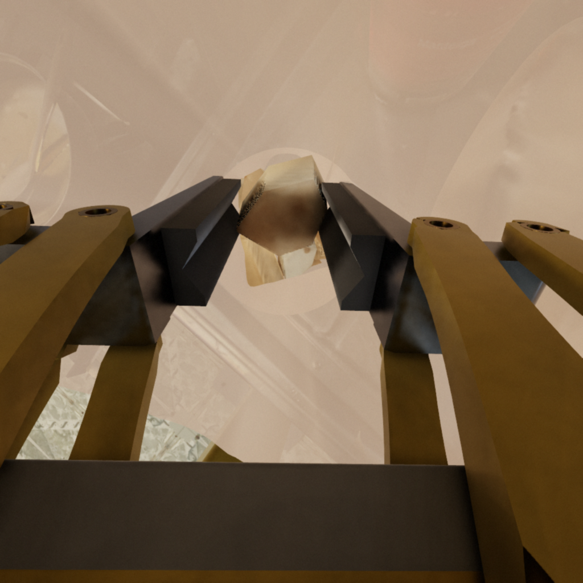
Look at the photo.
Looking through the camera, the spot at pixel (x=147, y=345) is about 2.4 inches away.
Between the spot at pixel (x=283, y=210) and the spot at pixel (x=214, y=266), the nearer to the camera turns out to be the spot at pixel (x=214, y=266).
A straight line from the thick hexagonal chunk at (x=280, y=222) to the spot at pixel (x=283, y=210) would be 0.2 inches long.
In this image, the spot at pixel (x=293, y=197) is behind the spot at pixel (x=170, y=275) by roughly 1.7 inches.
